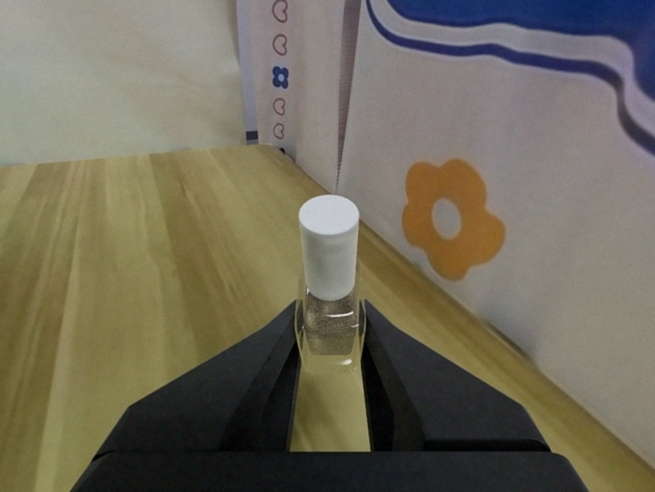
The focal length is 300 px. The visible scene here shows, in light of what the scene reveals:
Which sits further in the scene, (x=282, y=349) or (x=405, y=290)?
(x=405, y=290)

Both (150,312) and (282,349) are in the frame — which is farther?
(150,312)

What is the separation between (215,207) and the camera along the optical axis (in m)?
0.372

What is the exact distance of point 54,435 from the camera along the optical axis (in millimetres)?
165

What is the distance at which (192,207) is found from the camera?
37.0 centimetres

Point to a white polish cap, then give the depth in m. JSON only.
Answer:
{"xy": [332, 254], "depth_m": 0.078}

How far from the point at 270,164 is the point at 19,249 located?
31.7cm

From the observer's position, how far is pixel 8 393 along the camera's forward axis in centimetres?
18.2

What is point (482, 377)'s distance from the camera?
20.8 centimetres

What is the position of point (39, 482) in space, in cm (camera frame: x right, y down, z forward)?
(-14.0, 11.5, 14.9)

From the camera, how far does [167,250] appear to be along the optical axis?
0.299 metres

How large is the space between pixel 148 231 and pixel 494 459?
35.6 centimetres

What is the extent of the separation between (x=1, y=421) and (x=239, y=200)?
28.0 centimetres

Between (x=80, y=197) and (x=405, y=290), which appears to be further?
(x=80, y=197)

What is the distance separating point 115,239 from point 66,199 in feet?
0.400

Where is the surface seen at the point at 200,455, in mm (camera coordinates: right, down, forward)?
(-18, 29, 43)

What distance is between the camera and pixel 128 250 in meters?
0.295

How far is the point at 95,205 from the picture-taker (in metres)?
0.358
